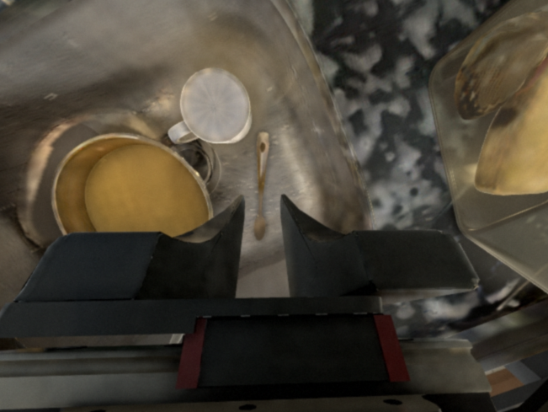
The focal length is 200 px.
Query: What's the distance from my viewpoint to the white mug at pixel column 219, row 115 (cm)?
Result: 22.9 centimeters
Query: What distance separates the point at column 320, row 190 from the camera (cm)?
Result: 32.5 centimeters
Query: Please compare the metal spoon at pixel column 264, row 143 and the point at column 220, row 8 and say which is nearer to the camera.
Result: the point at column 220, row 8
Query: For this photo, is the point at column 412, row 355 or the point at column 208, row 94 closer to the camera?
Result: the point at column 412, row 355
Query: camera to the point at column 13, row 296 distance pls
Give it in cm.
Result: 23.0 centimeters
